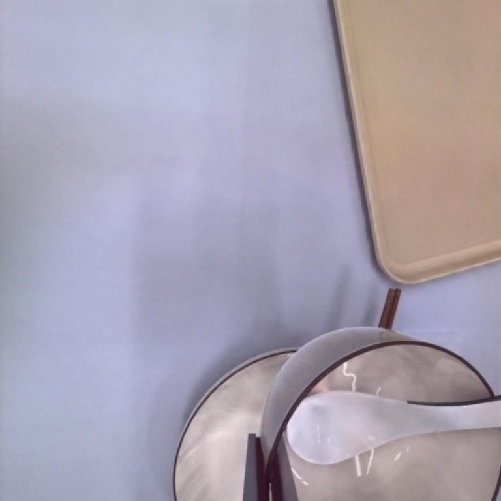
how far from the white soup spoon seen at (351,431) are the gripper tips right now
(in cm) Roughly is fine. Say it as you would aloud.
Answer:
Six centimetres
Which way should the end effector shift to line up with the brown wooden chopstick seen at (391,315), left or right?
Answer:
Right
in gripper frame, up/down to the brown wooden chopstick seen at (391,315) (cm)? Roughly is fine. Say it as you would aloud.
Answer:
Up four centimetres
How far ahead along the tool axis is the brown wooden chopstick seen at (391,315) from the TCP (cm)? Roughly is fine. Say it as you would aloud.
Answer:
Ten centimetres
